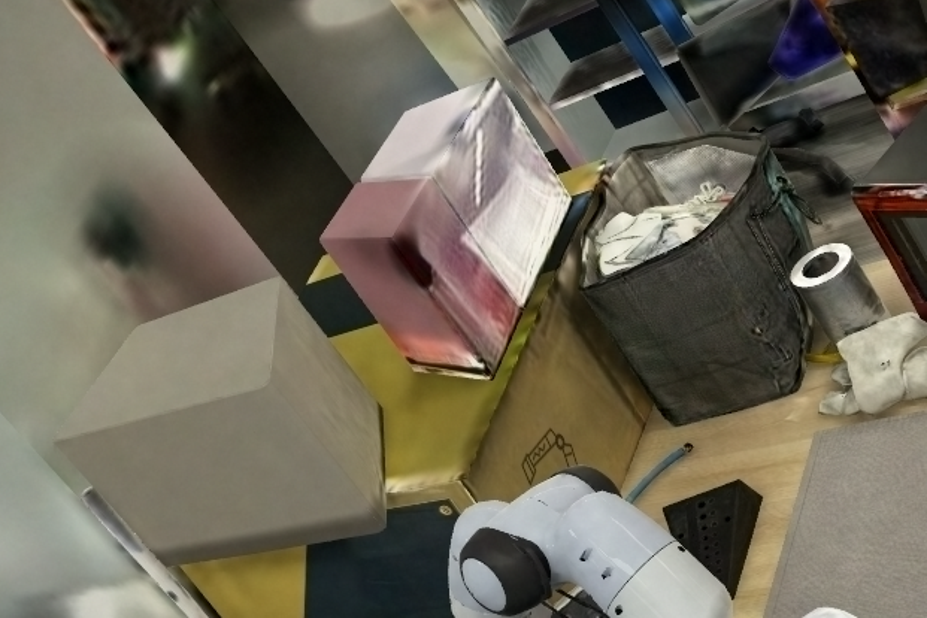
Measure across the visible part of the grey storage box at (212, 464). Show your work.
True size ≈ 44.5 cm
Endpoints: (131, 528), (346, 361)
Size in pixels = √((346 − 131)² + (528 − 361)²) = 272 px
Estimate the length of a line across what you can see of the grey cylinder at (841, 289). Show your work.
True size ≈ 9.8 cm
Endpoints: (810, 310), (865, 275)
Size in pixels = √((865 − 810)² + (310 − 275)²) = 65 px
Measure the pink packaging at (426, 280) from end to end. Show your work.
True size ≈ 39.2 cm
Endpoints: (355, 183), (495, 375)
Size in pixels = √((495 − 355)² + (375 − 183)²) = 238 px
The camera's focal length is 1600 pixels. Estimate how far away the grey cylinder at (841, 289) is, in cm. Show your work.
Distance = focal length × true size ÷ size in pixels = 1600 × 9.8 ÷ 65 = 241.2 cm
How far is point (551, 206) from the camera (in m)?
2.671
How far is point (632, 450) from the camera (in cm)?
266.5
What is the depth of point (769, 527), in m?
2.323
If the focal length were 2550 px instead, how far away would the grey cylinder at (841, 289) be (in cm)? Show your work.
Distance = focal length × true size ÷ size in pixels = 2550 × 9.8 ÷ 65 = 384.5 cm
